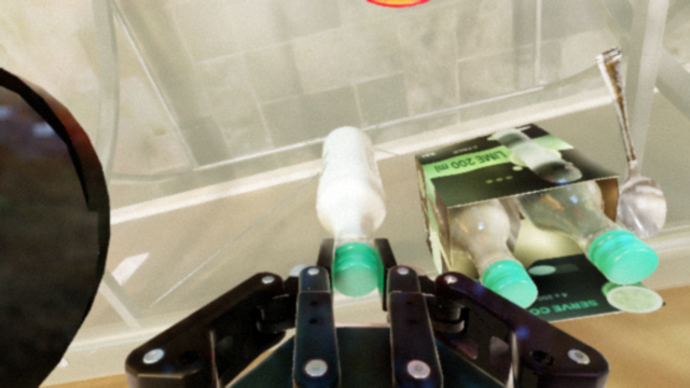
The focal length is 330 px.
Depth comparison of the silver spoon at column 643, row 202 and the bottle at column 353, row 162: the farther is the silver spoon.
The point at column 519, row 153 appears at a camera distance of 262 millimeters.
Along the camera's viewing axis, the point at column 563, row 148 is 252 millimeters out.
